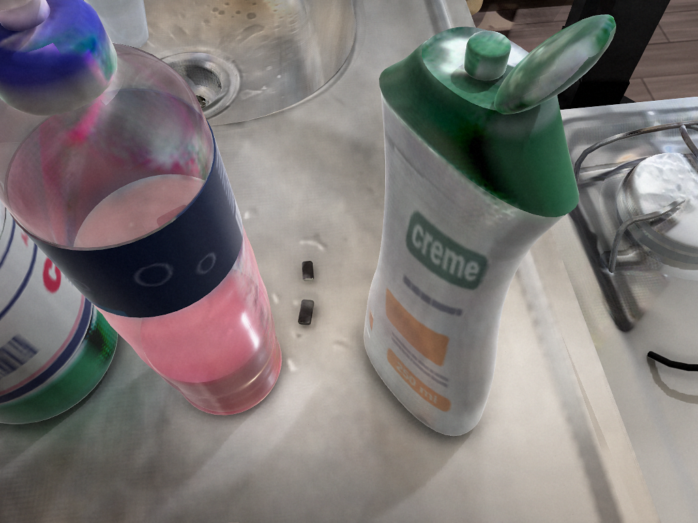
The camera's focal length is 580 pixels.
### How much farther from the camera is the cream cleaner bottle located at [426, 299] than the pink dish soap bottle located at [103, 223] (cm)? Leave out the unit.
6.3

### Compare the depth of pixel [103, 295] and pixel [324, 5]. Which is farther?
pixel [324, 5]

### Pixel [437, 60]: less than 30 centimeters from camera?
Yes.

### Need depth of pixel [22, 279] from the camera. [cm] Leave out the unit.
23.9

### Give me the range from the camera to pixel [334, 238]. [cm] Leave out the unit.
37.1

